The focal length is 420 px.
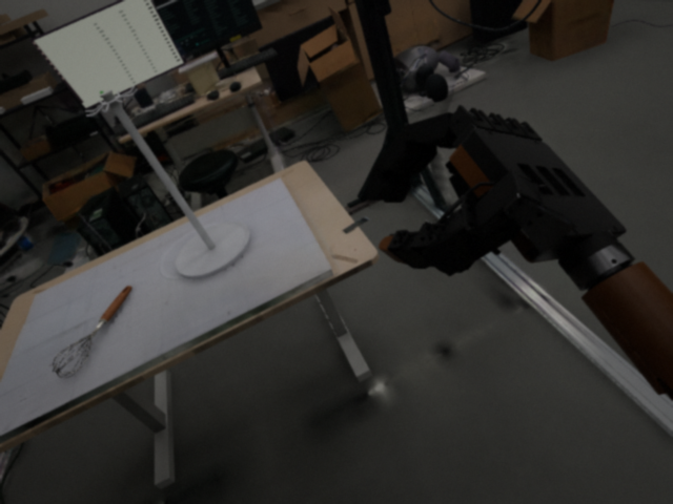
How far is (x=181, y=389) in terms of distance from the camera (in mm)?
1621

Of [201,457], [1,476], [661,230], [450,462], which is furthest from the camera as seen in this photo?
[1,476]

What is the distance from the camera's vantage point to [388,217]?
6.627 ft

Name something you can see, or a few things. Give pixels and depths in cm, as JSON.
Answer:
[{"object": "whisk", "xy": [105, 319], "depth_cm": 97.8}, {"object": "white hanging stand", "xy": [198, 260], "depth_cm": 105.5}]

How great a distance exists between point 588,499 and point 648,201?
1.146 meters

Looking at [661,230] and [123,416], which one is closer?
[661,230]

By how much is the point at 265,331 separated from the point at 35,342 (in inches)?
32.33

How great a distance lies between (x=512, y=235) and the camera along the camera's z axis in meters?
0.298

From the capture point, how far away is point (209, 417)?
4.856 feet

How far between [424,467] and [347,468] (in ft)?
0.713

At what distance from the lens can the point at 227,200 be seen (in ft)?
4.348

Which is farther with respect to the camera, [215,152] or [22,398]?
[215,152]

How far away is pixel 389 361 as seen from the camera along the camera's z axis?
1419 millimetres

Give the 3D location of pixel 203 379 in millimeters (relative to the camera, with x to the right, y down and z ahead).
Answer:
(-512, 492, 1621)

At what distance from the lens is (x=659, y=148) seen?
1.784 meters

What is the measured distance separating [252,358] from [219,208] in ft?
2.146

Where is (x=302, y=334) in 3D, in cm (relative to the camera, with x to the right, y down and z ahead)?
(-13.3, 32.0, 163.5)

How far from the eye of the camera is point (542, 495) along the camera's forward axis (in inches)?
39.67
